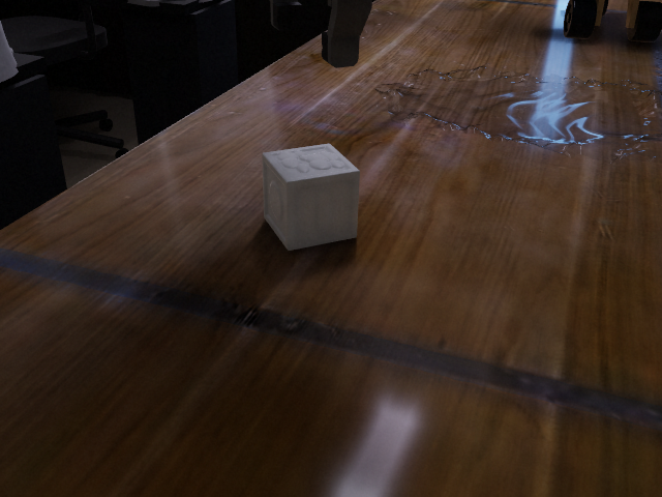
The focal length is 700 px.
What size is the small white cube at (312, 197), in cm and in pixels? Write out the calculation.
True size ≈ 7.4 cm
Opposite edges: (305, 147), (319, 244)
Apparent size = √((319 − 305)² + (244 − 147)²) = 98 px
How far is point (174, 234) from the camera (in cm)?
50.7
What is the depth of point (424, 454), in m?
0.332
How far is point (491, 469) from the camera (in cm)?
32.5
